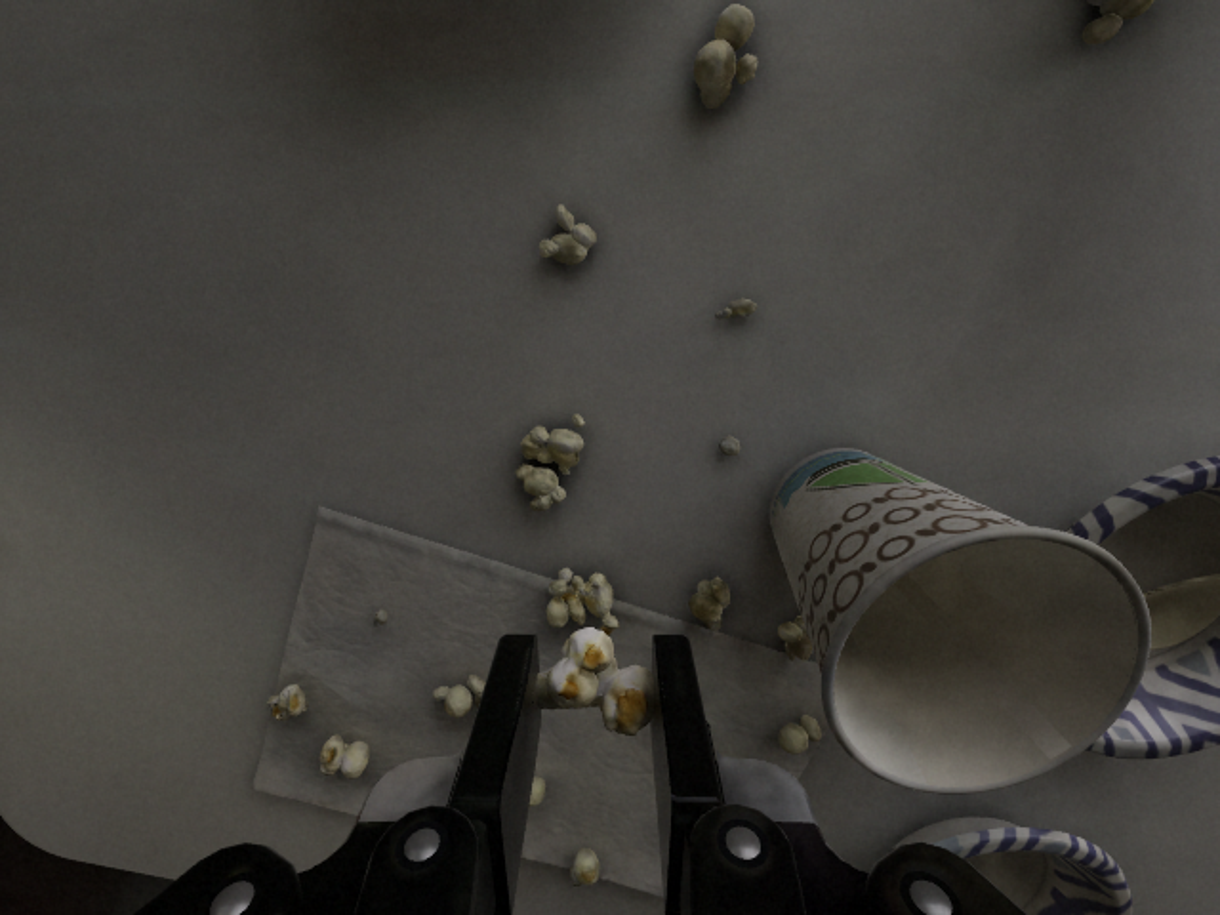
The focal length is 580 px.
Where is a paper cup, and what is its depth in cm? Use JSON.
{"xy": [976, 700], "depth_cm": 19.5}
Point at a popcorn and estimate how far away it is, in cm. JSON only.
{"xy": [631, 706], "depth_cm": 10.0}
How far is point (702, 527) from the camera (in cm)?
27.0
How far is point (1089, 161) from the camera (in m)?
0.220
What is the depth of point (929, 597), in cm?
23.4
